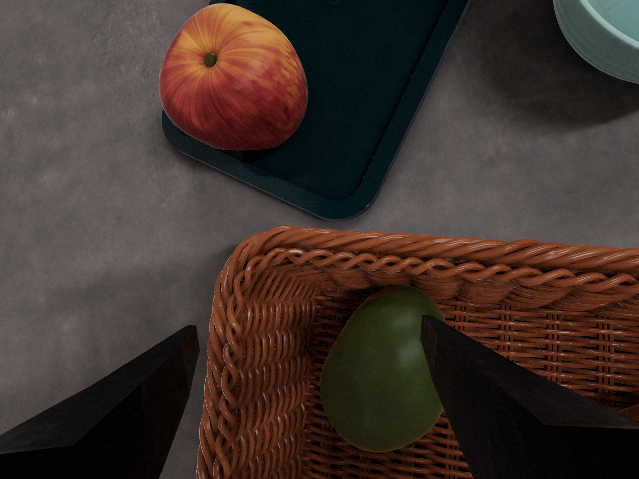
point (59,200) lateral offset from the fingertips (inches) = 8 to the left
closest to claw, point (274,461) or point (316,110) = point (274,461)
tool tip to point (59,200) along axis (inches) = 7
